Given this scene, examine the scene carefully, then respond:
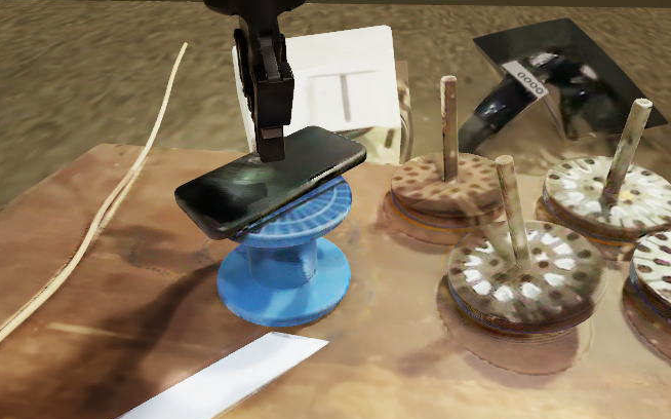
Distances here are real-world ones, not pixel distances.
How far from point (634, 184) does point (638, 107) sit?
122 mm

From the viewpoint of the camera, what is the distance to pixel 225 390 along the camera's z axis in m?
0.44

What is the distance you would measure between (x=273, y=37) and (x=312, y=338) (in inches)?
10.48

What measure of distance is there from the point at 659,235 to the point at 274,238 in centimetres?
40.2

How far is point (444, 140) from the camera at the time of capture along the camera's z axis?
60.0 centimetres

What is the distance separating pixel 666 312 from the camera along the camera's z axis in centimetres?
46.2

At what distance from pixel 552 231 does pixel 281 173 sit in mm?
280

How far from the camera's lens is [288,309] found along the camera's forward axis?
494mm

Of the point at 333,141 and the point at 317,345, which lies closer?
the point at 317,345

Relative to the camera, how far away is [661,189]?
605 mm

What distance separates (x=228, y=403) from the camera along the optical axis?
42.7 centimetres

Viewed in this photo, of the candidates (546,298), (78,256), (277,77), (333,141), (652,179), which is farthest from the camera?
(652,179)

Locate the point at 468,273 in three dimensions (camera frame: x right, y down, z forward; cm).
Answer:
(12.8, 6.2, 50.3)

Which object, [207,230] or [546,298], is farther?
[546,298]

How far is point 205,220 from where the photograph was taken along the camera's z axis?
428 mm

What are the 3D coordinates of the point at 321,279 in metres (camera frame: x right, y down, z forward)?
(-0.014, 0.070, 0.523)

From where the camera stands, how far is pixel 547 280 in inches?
18.74

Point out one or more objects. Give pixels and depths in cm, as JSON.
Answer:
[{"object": "blue spool", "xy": [310, 268], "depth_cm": 51.3}, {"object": "brown perforated disc", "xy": [461, 193], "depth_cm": 61.4}, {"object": "black phone", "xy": [268, 184], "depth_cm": 47.1}]
